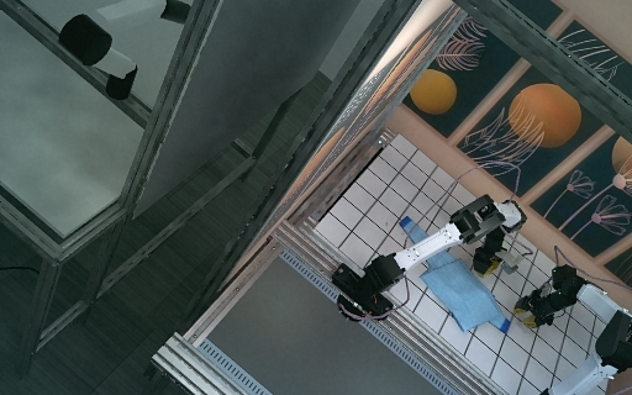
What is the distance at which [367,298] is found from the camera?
1.751 metres

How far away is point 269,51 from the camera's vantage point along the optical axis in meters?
1.666

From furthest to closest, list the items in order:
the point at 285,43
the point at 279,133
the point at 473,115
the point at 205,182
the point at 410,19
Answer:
the point at 279,133 → the point at 205,182 → the point at 473,115 → the point at 285,43 → the point at 410,19

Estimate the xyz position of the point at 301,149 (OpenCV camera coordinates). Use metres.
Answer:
(-0.030, -0.100, 1.281)

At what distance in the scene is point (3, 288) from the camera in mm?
2102

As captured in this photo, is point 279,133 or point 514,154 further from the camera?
point 279,133

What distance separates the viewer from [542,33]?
0.948 meters

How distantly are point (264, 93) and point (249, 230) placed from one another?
634 millimetres

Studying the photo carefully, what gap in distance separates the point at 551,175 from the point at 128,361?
164.0cm

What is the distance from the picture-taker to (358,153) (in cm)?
228.0

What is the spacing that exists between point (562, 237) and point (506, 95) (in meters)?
0.596

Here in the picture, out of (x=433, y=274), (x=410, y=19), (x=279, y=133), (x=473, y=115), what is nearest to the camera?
(x=410, y=19)

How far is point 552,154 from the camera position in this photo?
2.135 metres

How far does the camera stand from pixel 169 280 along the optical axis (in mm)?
2411

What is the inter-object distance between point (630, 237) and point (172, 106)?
5.487ft

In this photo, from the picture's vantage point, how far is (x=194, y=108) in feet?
4.799

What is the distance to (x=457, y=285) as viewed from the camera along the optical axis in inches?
78.26

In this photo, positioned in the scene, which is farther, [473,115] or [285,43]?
[473,115]

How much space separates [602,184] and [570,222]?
0.650 ft

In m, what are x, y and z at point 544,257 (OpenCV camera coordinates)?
(0.875, 0.229, 2.324)

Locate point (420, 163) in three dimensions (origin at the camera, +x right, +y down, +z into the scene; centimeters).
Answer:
(39.8, -13.0, 232.0)

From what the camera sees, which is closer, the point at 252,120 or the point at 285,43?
the point at 285,43

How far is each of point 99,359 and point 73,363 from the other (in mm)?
85
